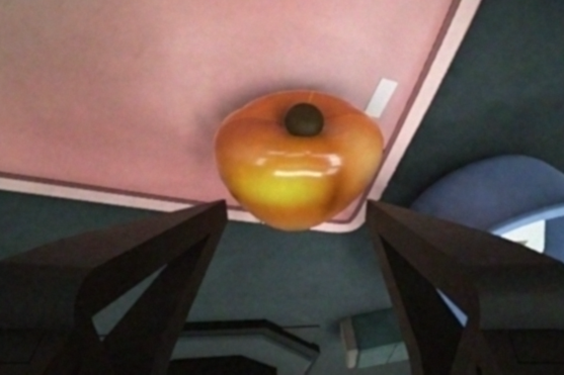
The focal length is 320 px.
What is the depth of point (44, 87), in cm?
10.8
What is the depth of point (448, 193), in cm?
16.3
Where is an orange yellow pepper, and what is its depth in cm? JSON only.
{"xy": [331, 146], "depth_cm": 9.2}
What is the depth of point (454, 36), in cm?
11.6
